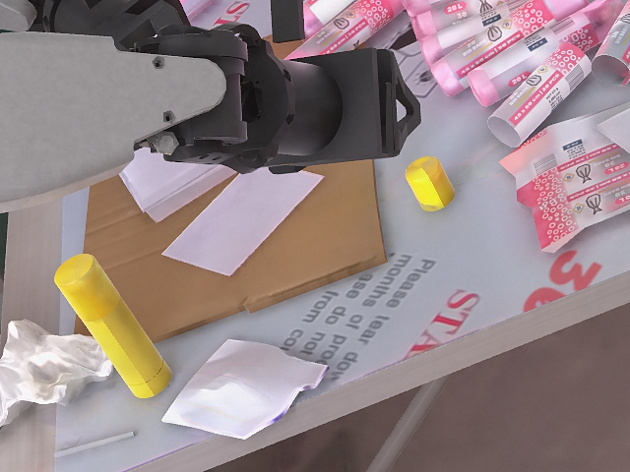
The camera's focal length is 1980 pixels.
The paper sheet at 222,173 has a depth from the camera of 5 feet.
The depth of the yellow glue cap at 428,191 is 4 feet.
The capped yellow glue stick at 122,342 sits 4 feet from the camera.
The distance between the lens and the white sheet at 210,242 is 5 feet.
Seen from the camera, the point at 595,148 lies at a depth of 4 feet.
